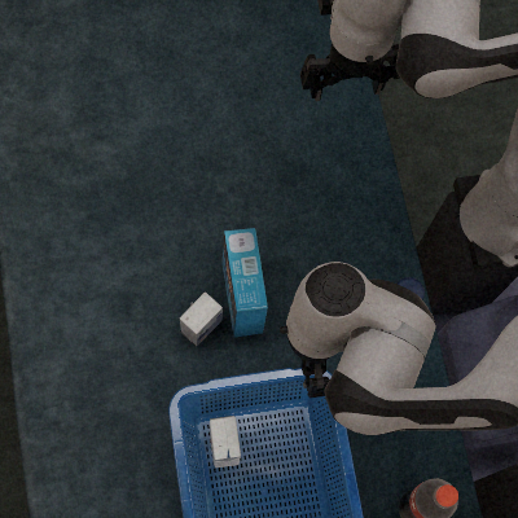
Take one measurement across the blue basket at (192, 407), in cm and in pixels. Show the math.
Physical span ≈ 27.1 cm
Edge pixels: (175, 464), (348, 439)
Span in pixels = √((348 − 175)² + (464 − 439)²) = 175 px
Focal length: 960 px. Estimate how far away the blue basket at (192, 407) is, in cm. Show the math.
Distance from the camera = focal length × physical span ÷ span in pixels = 960 × 27.1 ÷ 175 = 148.7 cm
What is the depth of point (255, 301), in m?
1.507
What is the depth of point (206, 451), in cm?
158.1
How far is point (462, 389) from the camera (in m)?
1.047
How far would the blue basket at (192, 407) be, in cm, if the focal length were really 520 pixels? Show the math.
Distance from the camera = focal length × physical span ÷ span in pixels = 520 × 27.1 ÷ 175 = 80.5 cm
